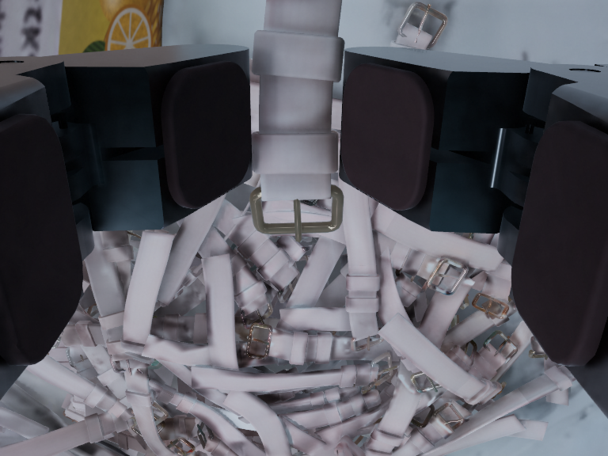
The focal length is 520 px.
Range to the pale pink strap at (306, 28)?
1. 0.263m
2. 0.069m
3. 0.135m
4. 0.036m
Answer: 3.
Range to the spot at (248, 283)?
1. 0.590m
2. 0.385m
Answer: 2.
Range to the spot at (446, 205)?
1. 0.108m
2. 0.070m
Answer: 1.
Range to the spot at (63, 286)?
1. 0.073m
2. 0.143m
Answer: 1.
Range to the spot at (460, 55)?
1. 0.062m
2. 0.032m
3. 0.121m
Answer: 3.
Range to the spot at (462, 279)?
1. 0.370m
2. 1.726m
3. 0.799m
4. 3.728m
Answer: 1.
